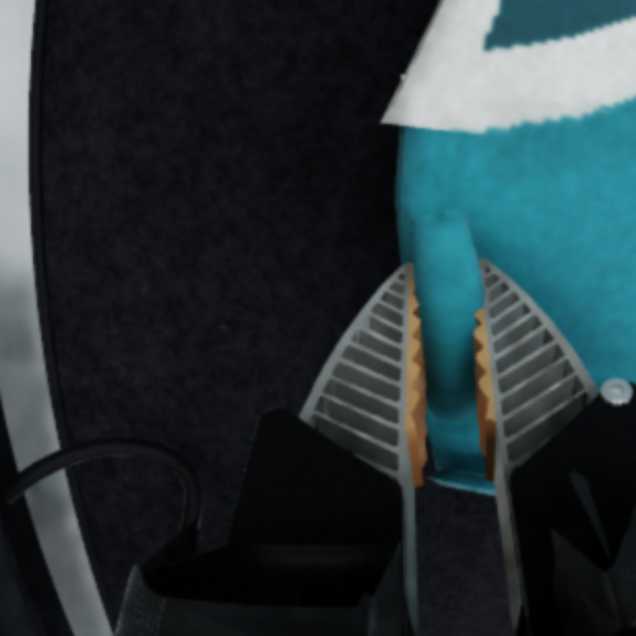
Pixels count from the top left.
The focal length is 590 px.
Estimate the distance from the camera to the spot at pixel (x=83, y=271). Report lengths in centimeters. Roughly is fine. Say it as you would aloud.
Sixteen centimetres
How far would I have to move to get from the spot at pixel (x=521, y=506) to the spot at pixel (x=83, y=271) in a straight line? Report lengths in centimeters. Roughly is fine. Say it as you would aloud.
Fourteen centimetres
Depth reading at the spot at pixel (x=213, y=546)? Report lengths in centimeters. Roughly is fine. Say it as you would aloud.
Twenty centimetres
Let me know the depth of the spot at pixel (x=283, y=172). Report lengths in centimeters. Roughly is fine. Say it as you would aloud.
Fifteen centimetres
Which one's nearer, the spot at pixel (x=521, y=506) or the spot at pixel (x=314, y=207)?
The spot at pixel (x=521, y=506)
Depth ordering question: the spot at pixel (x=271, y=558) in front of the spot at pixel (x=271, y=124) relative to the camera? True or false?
True
